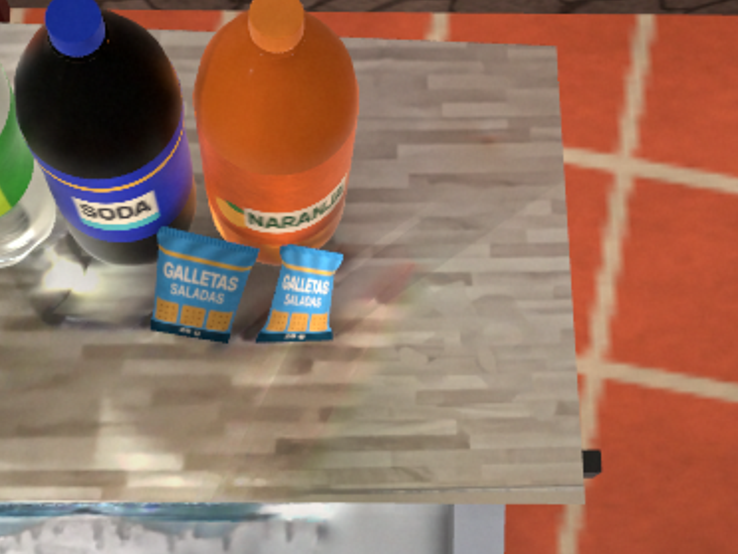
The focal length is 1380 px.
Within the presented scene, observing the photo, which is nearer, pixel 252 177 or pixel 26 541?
pixel 252 177

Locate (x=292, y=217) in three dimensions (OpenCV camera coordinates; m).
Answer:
(-0.051, -0.040, 0.923)

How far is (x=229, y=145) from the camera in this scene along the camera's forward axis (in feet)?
2.712

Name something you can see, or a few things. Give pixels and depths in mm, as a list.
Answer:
- orange soda bottle (264,183): 857 mm
- blue cracker packet (185,269): 975 mm
- dark cola bottle (68,104): 779 mm

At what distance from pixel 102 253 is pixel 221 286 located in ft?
0.297

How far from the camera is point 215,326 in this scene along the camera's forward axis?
3.335 ft

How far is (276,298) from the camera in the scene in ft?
3.310

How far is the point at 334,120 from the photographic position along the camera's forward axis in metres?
0.819

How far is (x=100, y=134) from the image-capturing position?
2.611 feet

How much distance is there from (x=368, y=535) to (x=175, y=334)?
23.1 cm

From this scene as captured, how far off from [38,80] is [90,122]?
0.120 ft

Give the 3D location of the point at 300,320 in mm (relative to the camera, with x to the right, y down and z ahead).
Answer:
(-51, 32, 1017)

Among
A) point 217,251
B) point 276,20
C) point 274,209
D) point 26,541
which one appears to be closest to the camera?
point 276,20

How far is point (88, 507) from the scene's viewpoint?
1.100 metres

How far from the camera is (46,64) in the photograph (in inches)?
30.37

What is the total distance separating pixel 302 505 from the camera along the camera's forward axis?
1107 millimetres

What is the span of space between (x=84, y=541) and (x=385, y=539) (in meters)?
0.242

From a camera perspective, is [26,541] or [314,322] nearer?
[314,322]
